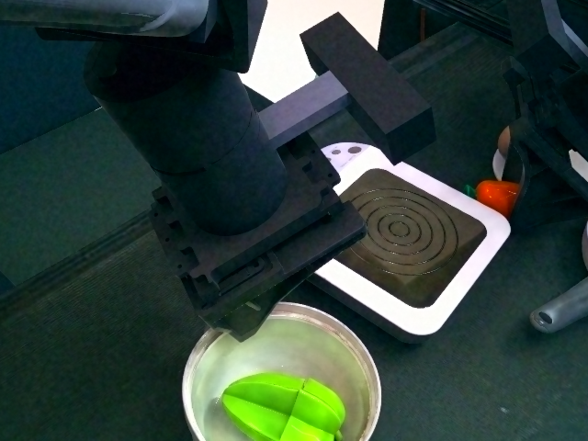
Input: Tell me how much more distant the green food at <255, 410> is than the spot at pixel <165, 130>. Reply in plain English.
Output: From the camera, the green food at <255, 410> is more distant than the spot at pixel <165, 130> by 12.6cm.
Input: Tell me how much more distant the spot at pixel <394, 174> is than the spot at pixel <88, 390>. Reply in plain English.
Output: From the camera, the spot at pixel <394, 174> is more distant than the spot at pixel <88, 390> by 12.5cm.
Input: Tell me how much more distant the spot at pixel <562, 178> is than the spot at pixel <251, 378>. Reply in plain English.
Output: From the camera, the spot at pixel <562, 178> is more distant than the spot at pixel <251, 378> by 6.3cm.
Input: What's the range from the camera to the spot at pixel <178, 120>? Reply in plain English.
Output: The z-distance from the camera to the spot at pixel <178, 120> is 25.2cm.
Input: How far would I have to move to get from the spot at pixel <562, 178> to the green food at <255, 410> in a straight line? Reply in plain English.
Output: The actual distance between the spot at pixel <562, 178> and the green food at <255, 410> is close to 27.7cm.
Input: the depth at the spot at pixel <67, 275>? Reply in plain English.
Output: The range from the camera to the spot at pixel <67, 275> is 48.1cm.
